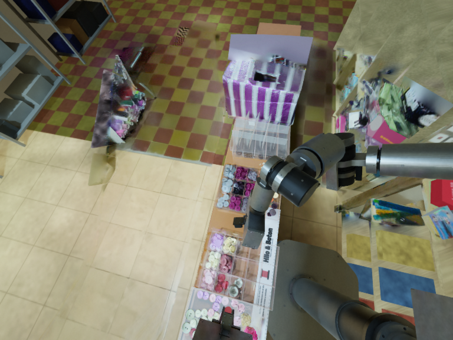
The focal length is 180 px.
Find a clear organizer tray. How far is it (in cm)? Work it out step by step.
Pixel: (258, 284)
Edge pixels: (204, 261), (276, 278)
Size in pixels = √((276 − 204)² + (278 − 261)²) = 74 px
True size ≈ 24.9 cm
Distance = focal length × true size / size in pixels = 180 × 24.9 / 74 = 60.6 cm
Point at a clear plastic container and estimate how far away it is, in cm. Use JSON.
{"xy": [258, 317], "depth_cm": 58.0}
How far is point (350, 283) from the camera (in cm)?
114.8
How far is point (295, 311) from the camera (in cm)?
110.6
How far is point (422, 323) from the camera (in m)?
0.360
